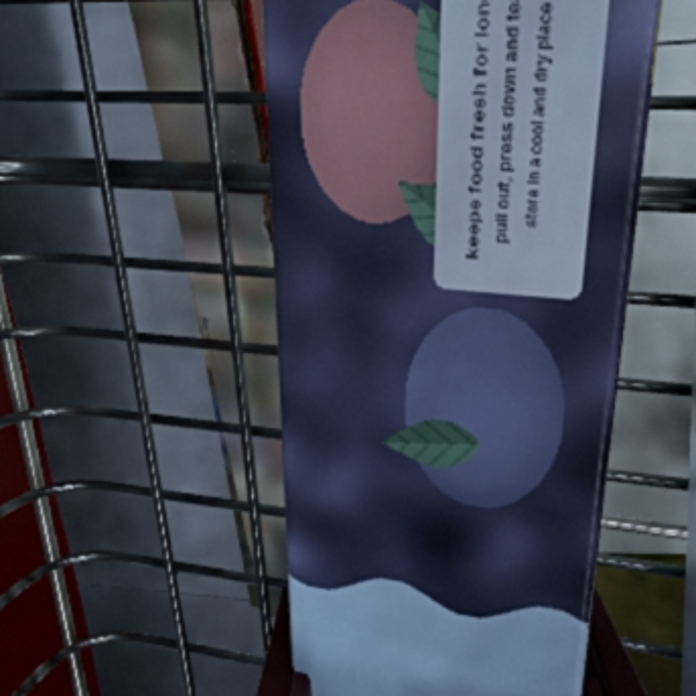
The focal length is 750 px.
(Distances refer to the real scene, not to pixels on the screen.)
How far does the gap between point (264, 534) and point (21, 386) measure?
0.37 m

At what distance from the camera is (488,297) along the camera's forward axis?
88 millimetres

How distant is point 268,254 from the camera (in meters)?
0.46

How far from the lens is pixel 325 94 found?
8.4 centimetres

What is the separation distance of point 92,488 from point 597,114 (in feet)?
0.56

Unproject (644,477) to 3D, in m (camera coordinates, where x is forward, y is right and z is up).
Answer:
(0.161, 0.063, -0.027)

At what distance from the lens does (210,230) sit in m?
0.46

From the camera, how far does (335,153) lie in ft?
0.28

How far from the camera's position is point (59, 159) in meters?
0.17

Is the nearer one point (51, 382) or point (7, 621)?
point (7, 621)

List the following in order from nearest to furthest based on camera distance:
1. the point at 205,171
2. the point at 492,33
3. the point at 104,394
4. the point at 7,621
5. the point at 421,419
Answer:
the point at 492,33
the point at 421,419
the point at 205,171
the point at 7,621
the point at 104,394

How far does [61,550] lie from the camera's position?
27.8 centimetres

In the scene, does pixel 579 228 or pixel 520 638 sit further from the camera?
pixel 520 638

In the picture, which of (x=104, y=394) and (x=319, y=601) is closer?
(x=319, y=601)

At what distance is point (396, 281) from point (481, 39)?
0.096ft

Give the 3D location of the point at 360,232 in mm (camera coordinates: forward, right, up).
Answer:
(89, 1, 14)

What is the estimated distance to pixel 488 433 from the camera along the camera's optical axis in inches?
3.74

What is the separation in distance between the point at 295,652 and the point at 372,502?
3.2 cm

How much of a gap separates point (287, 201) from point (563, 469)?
0.156 ft

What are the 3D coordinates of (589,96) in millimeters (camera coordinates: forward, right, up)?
(76, 25, 26)

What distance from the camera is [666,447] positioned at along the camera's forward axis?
1.881 feet

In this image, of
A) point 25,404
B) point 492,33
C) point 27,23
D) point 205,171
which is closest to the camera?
point 492,33

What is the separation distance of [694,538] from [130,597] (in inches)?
24.39
